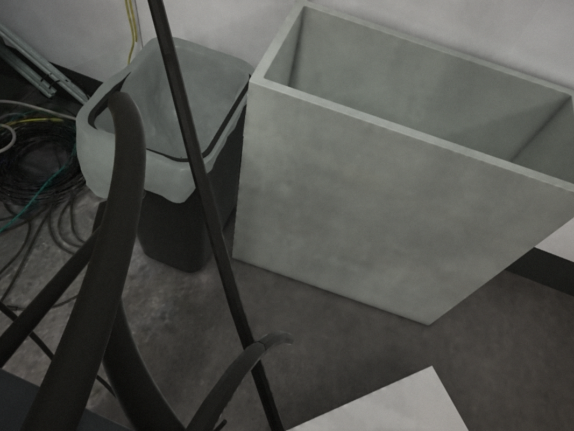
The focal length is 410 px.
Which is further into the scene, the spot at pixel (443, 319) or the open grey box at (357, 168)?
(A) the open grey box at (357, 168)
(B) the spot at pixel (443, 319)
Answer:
B
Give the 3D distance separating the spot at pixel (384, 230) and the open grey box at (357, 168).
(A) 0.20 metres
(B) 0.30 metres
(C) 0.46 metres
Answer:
A
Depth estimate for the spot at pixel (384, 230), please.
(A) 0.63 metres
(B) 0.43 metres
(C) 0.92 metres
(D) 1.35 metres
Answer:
C
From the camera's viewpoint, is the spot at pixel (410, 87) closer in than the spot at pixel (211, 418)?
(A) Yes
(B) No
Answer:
B
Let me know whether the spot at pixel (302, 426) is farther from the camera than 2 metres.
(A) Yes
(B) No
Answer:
B
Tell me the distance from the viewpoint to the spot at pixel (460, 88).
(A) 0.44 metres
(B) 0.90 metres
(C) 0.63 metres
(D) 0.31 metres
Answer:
B
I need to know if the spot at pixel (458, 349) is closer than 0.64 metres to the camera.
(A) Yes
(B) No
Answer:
B
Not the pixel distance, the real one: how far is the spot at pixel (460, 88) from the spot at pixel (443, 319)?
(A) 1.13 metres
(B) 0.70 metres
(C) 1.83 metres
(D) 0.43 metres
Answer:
B
